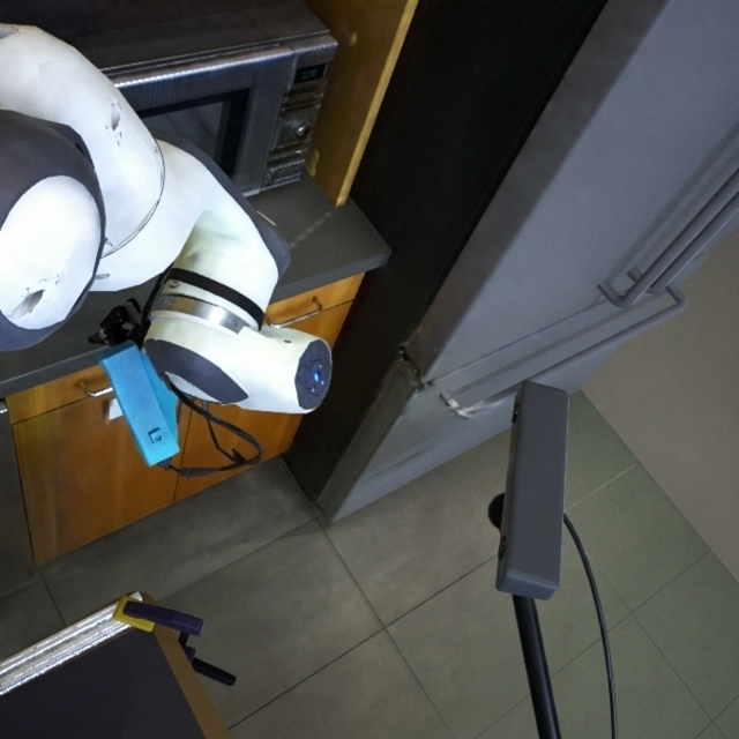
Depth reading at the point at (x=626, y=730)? Approx. 1.85 metres
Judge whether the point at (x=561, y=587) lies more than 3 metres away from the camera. No
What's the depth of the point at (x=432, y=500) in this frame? Approx. 2.04 metres
